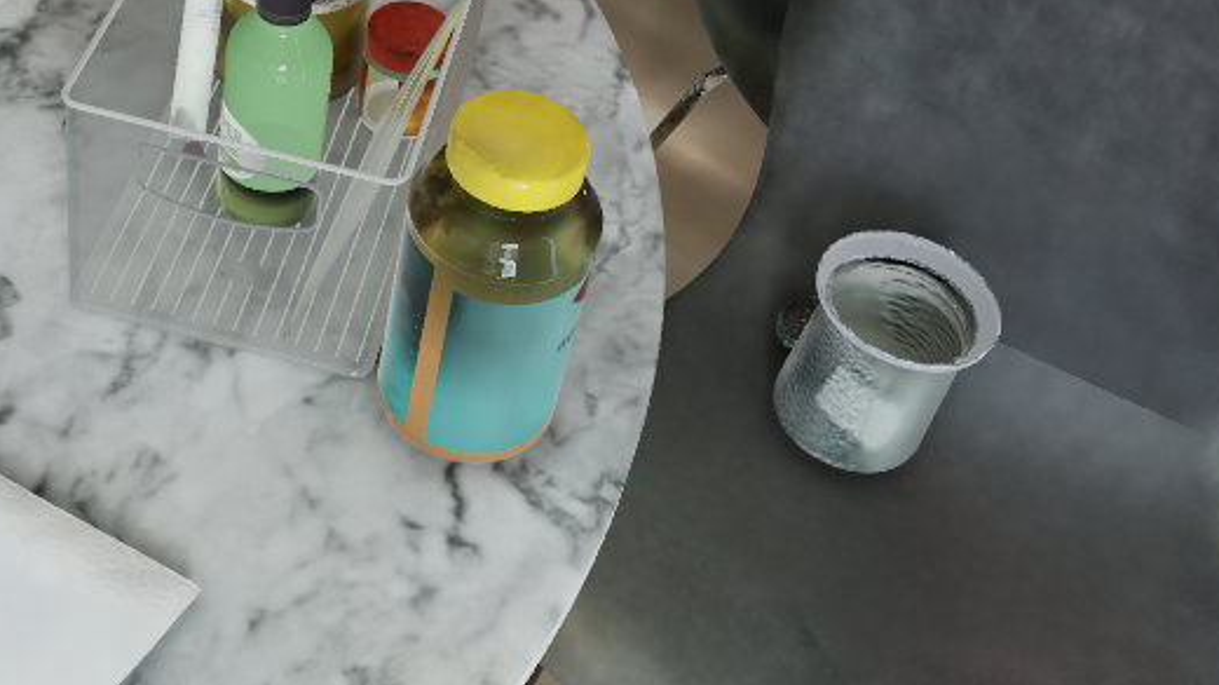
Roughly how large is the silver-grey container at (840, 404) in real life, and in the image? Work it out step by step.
Physical size ~ 16.1 cm
Edge pixels: (799, 447), (946, 249)
Size in the image = sqrt((946 - 799)**2 + (447 - 249)**2) = 247 px
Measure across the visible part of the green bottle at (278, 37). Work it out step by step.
Physical size ~ 4.5 cm
Edge pixels: (229, 33), (330, 42)
Size in the image = sqrt((330 - 229)**2 + (42 - 33)**2) = 101 px
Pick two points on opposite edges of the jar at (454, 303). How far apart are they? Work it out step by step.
Physical size ~ 7.8 cm
Edge pixels: (391, 288), (573, 331)
Size in the image = sqrt((573 - 391)**2 + (331 - 288)**2) = 187 px
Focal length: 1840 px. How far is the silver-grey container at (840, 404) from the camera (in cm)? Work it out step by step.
Depth = focal length * physical size / size in the image = 1840 * 16.1 / 247 = 119.9 cm
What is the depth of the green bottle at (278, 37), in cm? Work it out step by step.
Depth = focal length * physical size / size in the image = 1840 * 4.5 / 101 = 82.0 cm
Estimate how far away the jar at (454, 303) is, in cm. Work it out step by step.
Depth = focal length * physical size / size in the image = 1840 * 7.8 / 187 = 76.7 cm
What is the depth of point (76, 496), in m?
0.763
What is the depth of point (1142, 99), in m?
1.205
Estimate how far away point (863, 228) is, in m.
1.316
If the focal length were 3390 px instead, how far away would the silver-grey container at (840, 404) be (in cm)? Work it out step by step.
Depth = focal length * physical size / size in the image = 3390 * 16.1 / 247 = 221.0 cm
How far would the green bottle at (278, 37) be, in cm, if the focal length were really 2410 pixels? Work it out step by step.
Depth = focal length * physical size / size in the image = 2410 * 4.5 / 101 = 107.4 cm
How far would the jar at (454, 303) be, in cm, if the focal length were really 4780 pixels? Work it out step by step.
Depth = focal length * physical size / size in the image = 4780 * 7.8 / 187 = 199.4 cm
